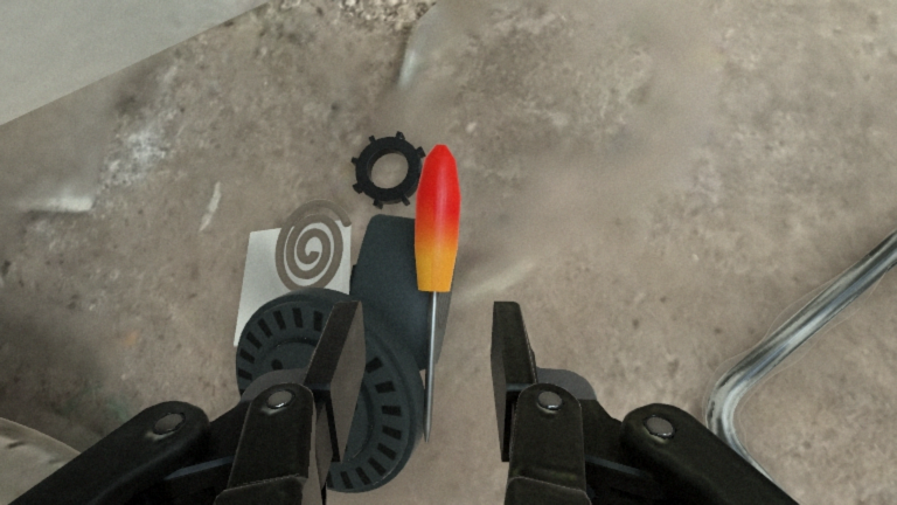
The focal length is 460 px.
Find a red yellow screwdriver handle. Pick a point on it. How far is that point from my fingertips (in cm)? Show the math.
Where the fingertips would meet: at (427, 327), depth ≈ 13.1 cm
Red yellow screwdriver handle: at (430, 255), depth ≈ 23.3 cm
Forward = object depth − fingertip depth = 23.3 − 13.1 = 10.2 cm
Right of the fingertips ≈ -0.3 cm
Down from the fingertips ≈ -2.0 cm
Straight-line distance = √(forward² + right² + down²) = √(10.2² + (-0.3)² + (-2.0)²) = 10.4 cm
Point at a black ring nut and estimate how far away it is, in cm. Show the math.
Location: (404, 194)
Opposite edges: (369, 197), (408, 141)
Size in pixels = √((408 − 369)² + (197 − 141)²) = 68 px
Real size ≈ 4.6 cm
Depth = focal length × real size ÷ size in pixels = 460 × 4.6 ÷ 68 = 31.1 cm
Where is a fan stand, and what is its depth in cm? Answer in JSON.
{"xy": [843, 302], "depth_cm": 24.6}
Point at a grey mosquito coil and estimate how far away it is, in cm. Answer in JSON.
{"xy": [332, 205], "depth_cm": 27.7}
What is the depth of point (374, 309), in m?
0.246
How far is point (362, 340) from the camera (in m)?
0.129
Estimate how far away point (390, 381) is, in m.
0.230
